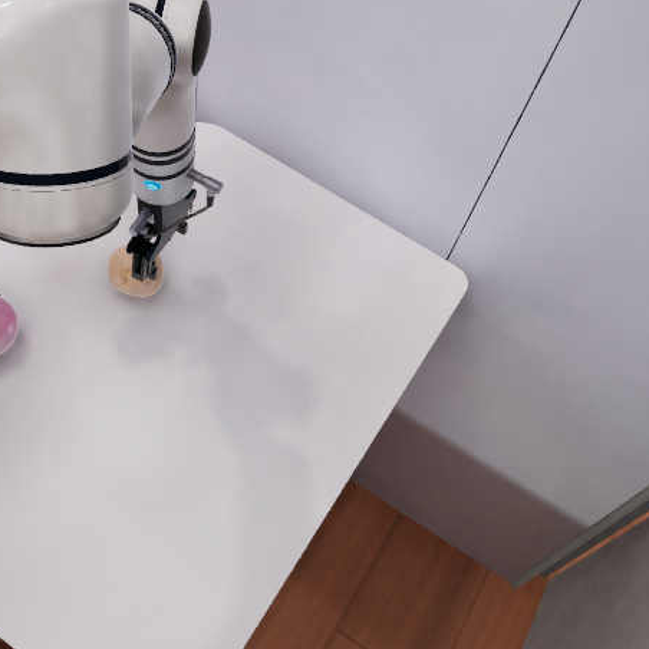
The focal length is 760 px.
> How far from the camera would you say the spot at pixel <266, 524> is?
(A) 75 cm (B) 130 cm
A
> How far from the camera would you say the spot at pixel <256, 221> is?
(A) 94 cm (B) 189 cm (C) 23 cm (D) 47 cm
A
> How far from the camera would you say the spot at pixel <137, 467> is?
(A) 36 cm (B) 76 cm
B
> How far from the camera would you say the spot at pixel <164, 376> is?
(A) 128 cm (B) 202 cm (C) 81 cm (D) 320 cm
C
> How far from the camera would you say the spot at pixel <165, 30> is?
(A) 74 cm (B) 41 cm
B
> How far from the camera would you say the spot at pixel <467, 442> is?
(A) 177 cm (B) 88 cm (C) 125 cm (D) 250 cm
C
